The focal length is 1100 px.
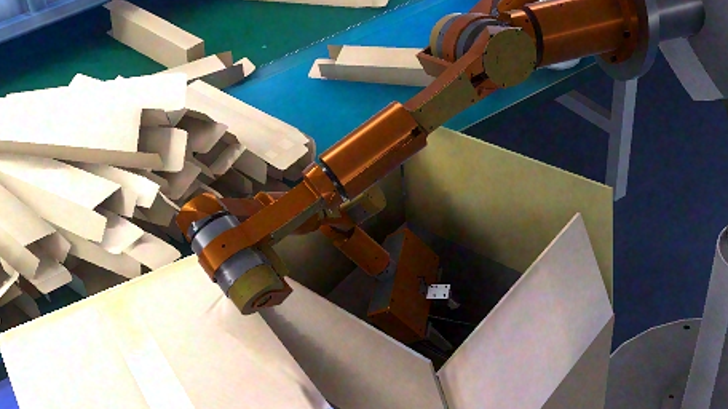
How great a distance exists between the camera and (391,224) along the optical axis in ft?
6.05

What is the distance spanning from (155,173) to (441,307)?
52.8 cm

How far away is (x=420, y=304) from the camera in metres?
1.68

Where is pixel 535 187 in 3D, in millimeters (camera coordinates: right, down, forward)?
(254, -25, 1641)

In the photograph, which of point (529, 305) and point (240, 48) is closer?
point (529, 305)

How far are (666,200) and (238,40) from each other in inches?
52.65

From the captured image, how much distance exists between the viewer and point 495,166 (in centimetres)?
167.2

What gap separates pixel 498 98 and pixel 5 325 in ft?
3.11

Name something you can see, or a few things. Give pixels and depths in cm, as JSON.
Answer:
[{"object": "beige cardboard sleeve", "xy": [134, 32], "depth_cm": 224.0}]

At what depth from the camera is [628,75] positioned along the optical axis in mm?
1446

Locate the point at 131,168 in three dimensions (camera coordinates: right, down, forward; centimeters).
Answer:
(-36.5, -5.6, 172.9)

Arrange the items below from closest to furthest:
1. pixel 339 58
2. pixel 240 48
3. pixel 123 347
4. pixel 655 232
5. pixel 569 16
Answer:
pixel 569 16
pixel 123 347
pixel 339 58
pixel 240 48
pixel 655 232

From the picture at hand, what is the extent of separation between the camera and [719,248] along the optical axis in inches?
69.35

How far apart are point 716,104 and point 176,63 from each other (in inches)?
71.63

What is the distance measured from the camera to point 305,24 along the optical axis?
2.30 metres

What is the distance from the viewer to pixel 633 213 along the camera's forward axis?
2.97 meters

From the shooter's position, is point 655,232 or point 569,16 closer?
point 569,16

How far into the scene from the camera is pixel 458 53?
136.0 cm
